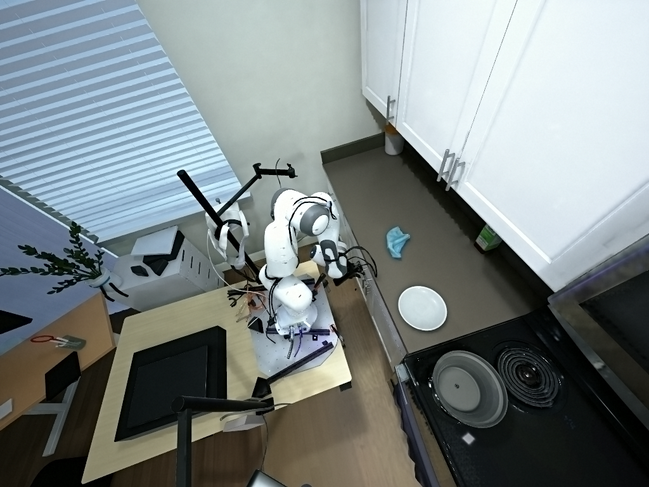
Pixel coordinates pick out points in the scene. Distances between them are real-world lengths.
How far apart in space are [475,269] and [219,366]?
51.42 inches

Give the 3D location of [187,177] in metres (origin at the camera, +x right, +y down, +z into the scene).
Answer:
(-0.477, -0.230, 0.798)

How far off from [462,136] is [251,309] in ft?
4.06

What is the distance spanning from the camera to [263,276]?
2.903ft

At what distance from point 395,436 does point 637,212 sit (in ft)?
5.61

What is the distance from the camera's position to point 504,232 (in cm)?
67.9

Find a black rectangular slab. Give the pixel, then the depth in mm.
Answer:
(152, 402), 997 mm

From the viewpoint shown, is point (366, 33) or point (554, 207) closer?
point (554, 207)

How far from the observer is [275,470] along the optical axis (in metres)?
1.49

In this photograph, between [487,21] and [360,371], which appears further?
[360,371]

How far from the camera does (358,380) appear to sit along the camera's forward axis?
170.3 centimetres

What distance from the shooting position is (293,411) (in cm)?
165.4

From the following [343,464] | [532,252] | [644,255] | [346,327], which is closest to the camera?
[644,255]

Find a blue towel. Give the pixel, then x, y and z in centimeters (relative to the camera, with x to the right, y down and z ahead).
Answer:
(393, 237), at (38.4, -3.3, 126.8)

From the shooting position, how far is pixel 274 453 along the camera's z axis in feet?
5.05

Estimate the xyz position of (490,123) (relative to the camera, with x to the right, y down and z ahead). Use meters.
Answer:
(0.446, -0.320, 0.614)

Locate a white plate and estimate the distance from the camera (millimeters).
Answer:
(419, 305), 1048 millimeters

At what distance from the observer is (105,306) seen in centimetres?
157.2

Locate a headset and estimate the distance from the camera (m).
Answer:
(236, 214), 1.044 m

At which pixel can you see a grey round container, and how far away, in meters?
(476, 375), 0.836 meters

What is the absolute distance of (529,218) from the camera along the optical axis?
1.951ft

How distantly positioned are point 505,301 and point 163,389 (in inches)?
61.51
